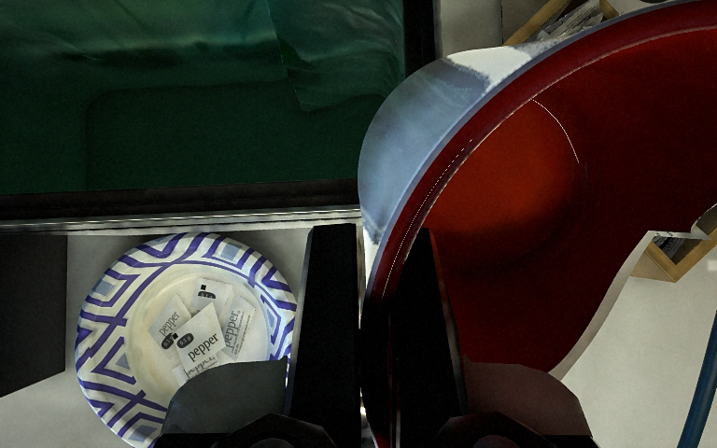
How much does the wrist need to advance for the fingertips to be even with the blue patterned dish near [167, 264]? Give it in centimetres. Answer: about 26.2cm
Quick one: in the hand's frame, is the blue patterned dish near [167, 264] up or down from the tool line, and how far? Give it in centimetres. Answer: down by 16.9cm
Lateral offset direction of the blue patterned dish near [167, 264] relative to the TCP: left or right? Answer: left
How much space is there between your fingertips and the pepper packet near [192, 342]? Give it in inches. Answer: about 13.9in
